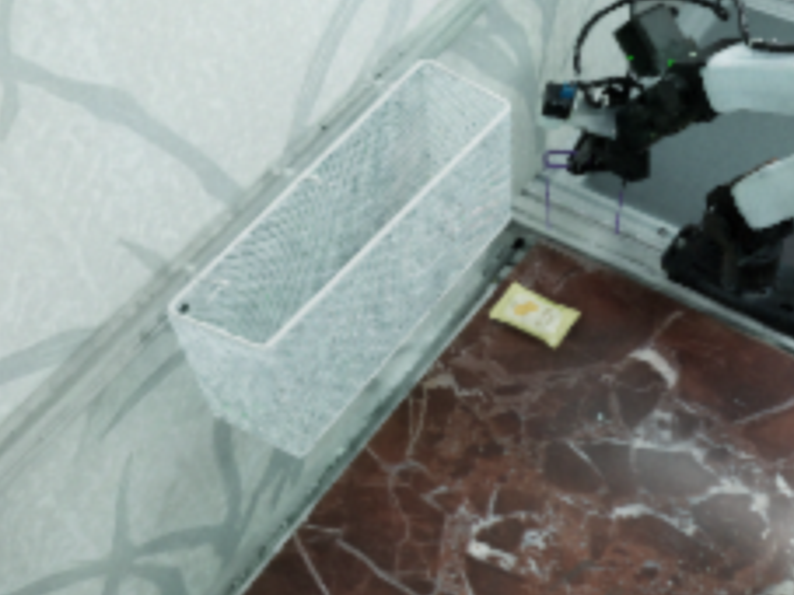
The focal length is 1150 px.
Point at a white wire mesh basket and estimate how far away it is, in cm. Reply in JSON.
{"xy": [239, 355], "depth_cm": 91.2}
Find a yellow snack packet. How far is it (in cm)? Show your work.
Location: (533, 313)
Edges: (500, 298), (565, 329)
Size in the image = √((565 − 500)² + (329 − 298)²) = 72 px
Actual size ≈ 8.7 cm
Depth = focal length × actual size / size in the image = 1150 × 8.7 / 72 = 139.0 cm
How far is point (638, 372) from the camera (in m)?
1.272
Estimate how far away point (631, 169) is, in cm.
129.6
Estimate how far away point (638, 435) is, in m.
1.220
